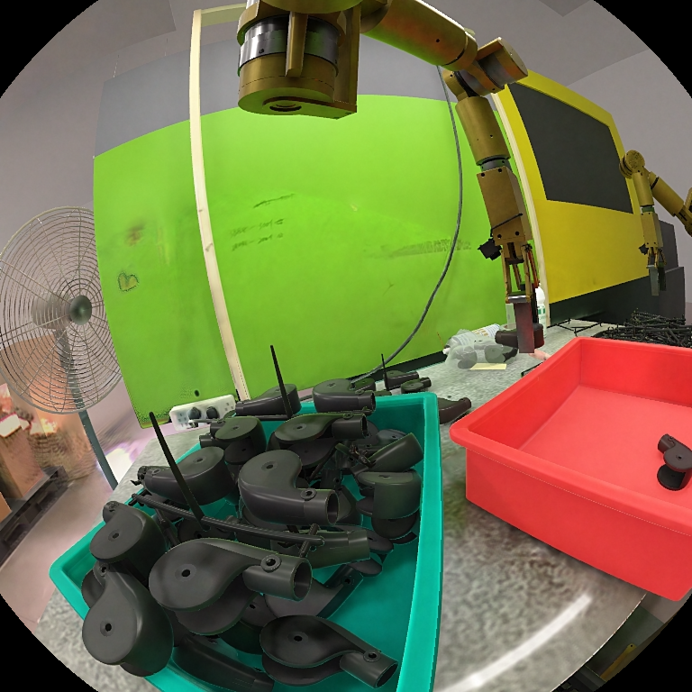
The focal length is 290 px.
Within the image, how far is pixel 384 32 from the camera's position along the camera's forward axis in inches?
6.21

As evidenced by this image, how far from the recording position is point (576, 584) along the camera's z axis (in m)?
0.11

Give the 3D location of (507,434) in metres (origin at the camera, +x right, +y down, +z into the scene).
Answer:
(0.173, 0.095, 0.271)

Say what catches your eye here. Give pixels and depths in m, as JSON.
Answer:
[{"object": "clear bag", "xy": [486, 350], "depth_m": 0.568}]

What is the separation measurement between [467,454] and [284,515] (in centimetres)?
17.2

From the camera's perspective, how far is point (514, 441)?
0.922 feet

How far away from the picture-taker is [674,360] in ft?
0.72

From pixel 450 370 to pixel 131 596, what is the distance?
0.63 metres

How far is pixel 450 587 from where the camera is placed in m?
0.16

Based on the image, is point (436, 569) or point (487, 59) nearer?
point (436, 569)

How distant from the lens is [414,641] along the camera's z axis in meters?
0.07

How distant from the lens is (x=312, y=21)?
11.1cm

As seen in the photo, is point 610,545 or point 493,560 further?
point 493,560

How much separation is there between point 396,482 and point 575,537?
0.15 metres

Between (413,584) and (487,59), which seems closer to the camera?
(413,584)

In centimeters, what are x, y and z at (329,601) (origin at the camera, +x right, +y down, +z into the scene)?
(-1.1, 17.1, 14.4)

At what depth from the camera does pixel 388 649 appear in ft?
0.38

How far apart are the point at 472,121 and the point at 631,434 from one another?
436 mm
